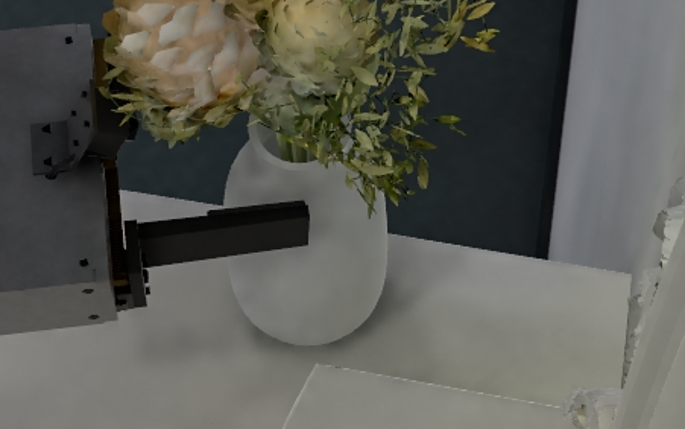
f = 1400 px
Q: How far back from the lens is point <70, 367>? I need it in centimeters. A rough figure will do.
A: 80cm
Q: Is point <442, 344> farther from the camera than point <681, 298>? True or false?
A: true
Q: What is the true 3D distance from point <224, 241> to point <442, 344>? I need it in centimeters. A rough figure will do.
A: 20cm
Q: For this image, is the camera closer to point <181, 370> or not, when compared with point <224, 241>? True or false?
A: false
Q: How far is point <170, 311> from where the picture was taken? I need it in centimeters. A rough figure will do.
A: 82cm
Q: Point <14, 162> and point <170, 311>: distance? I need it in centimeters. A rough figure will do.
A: 20cm
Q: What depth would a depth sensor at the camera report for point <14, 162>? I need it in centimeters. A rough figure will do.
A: 64cm
